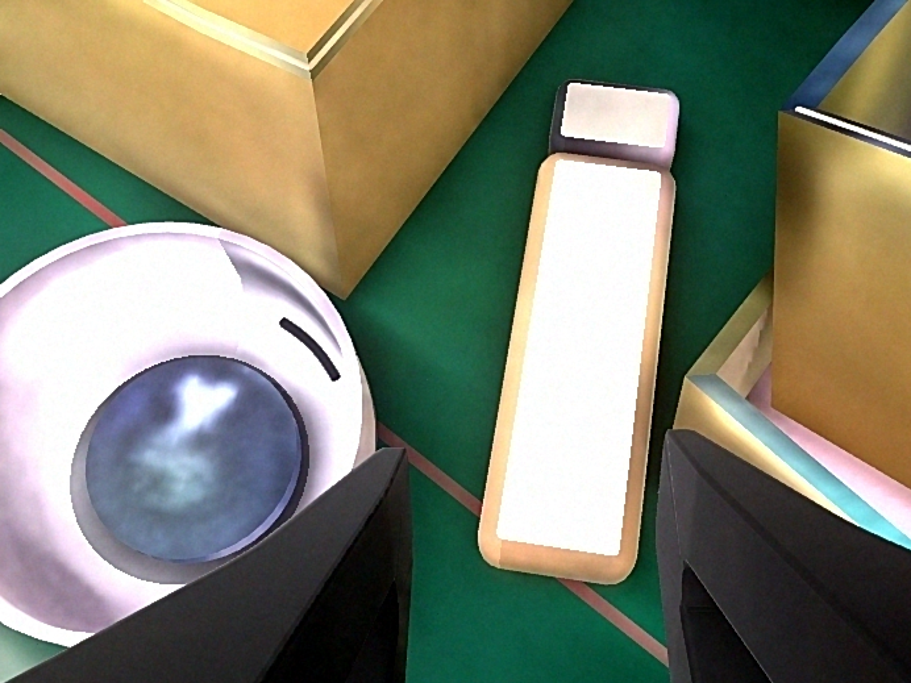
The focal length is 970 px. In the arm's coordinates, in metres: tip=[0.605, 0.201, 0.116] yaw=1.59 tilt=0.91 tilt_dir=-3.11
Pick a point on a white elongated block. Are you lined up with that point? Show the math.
White elongated block: at (589, 512)
Going straight down, the gripper lands at: (527, 584)
Gap right in the picture ≈ 0.009 m
Gap up in the picture ≈ 0.010 m
Picture right, in the arm's axes = (cos(yaw), sin(yaw)) = (cos(1.59), sin(1.59)) = (-0.019, 1.000)
Picture up, in the arm's axes = (-sin(yaw), cos(yaw)) = (-1.000, -0.019)
Move = gap right · picture right + gap up · picture up = 0.009 · (-0.019, 1.000) + 0.010 · (-1.000, -0.019) = (-0.010, 0.009) m
New position = tip + move = (0.605, 0.201) + (-0.010, 0.009) = (0.595, 0.210) m
Length of the move = √((-0.010)² + 0.009²) = 0.013 m
Lined up (within 0.02 m)? 0.013 < 0.02, so yes
